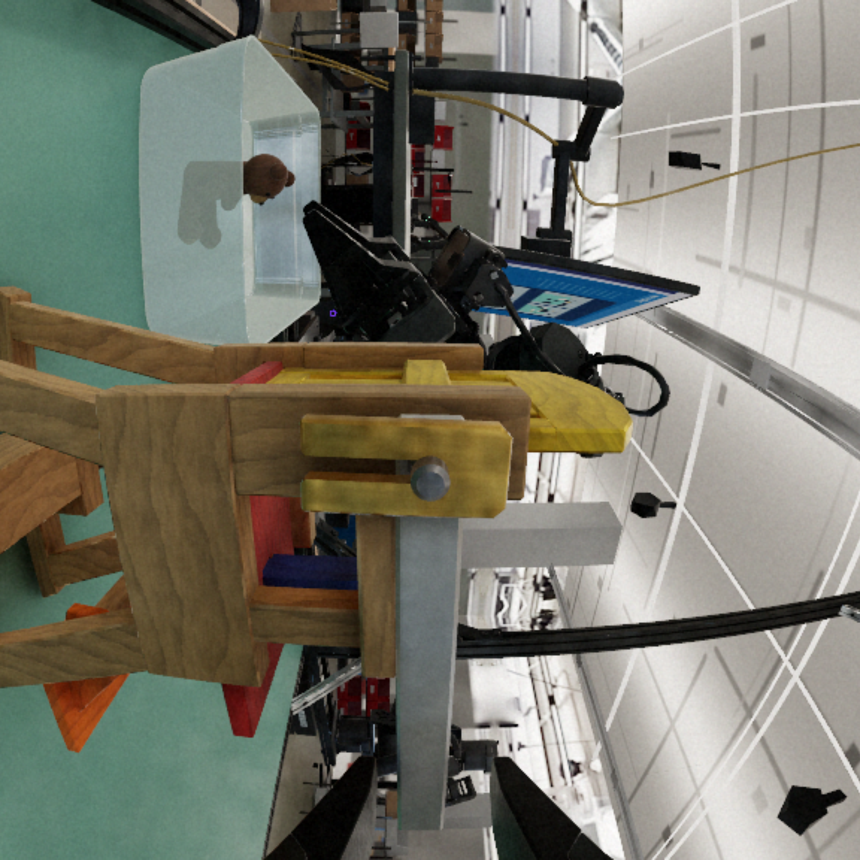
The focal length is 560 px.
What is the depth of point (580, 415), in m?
0.12
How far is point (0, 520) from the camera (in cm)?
13.3
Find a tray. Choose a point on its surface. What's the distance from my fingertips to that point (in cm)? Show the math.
Where the fingertips would meet: pixel (430, 764), depth ≈ 11.7 cm
Tray: pixel (423, 684), depth ≈ 10.8 cm
Forward = object depth - fingertip depth = 10.8 - 11.7 = -0.9 cm
Right of the fingertips ≈ -0.2 cm
Down from the fingertips ≈ -2.7 cm
Distance = √(forward² + right² + down²) = √((-0.9)² + (-0.2)² + (-2.7)²) = 2.9 cm
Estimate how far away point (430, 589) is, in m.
0.10
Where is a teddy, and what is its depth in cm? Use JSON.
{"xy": [262, 173], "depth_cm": 32.9}
